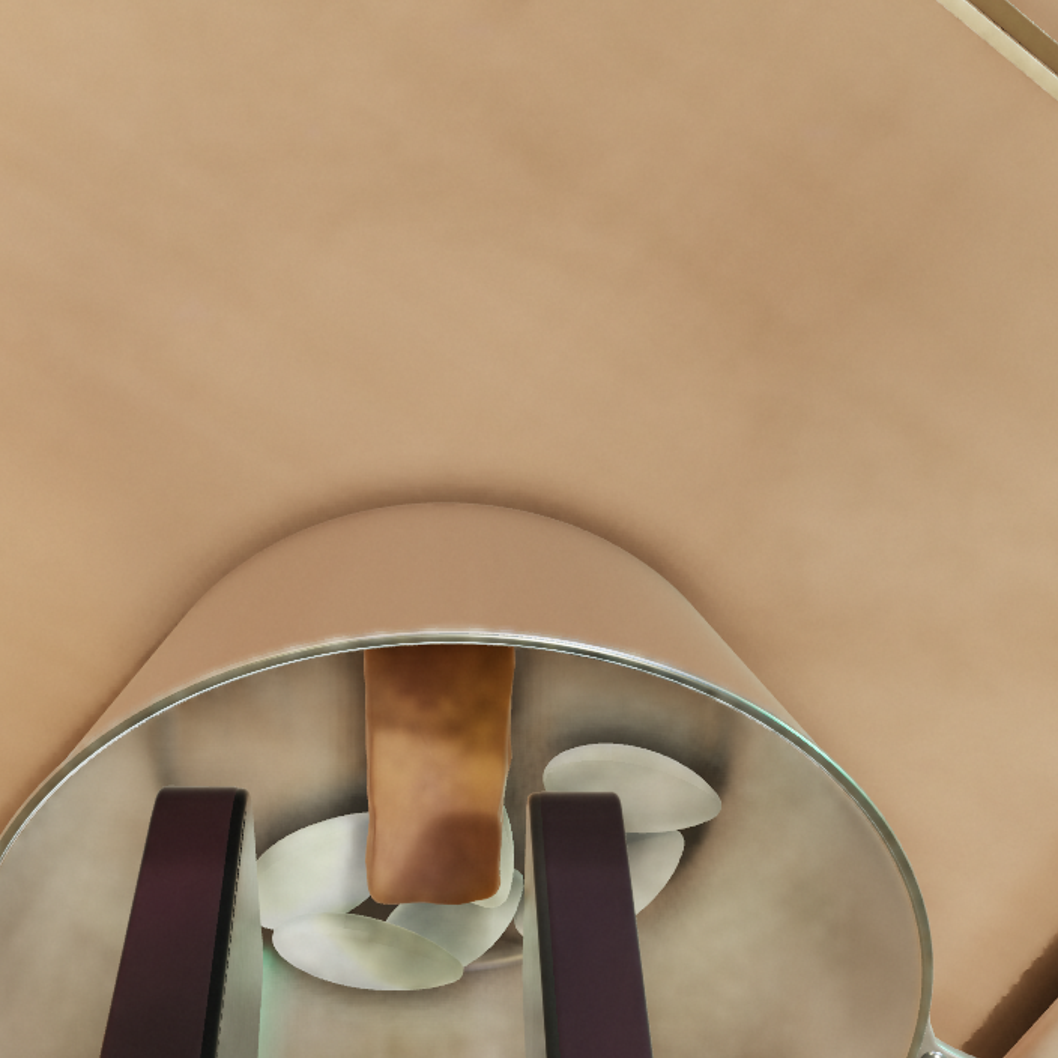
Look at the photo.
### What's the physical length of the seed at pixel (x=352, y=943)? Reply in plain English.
The estimate for the length of the seed at pixel (x=352, y=943) is 1.8 cm.

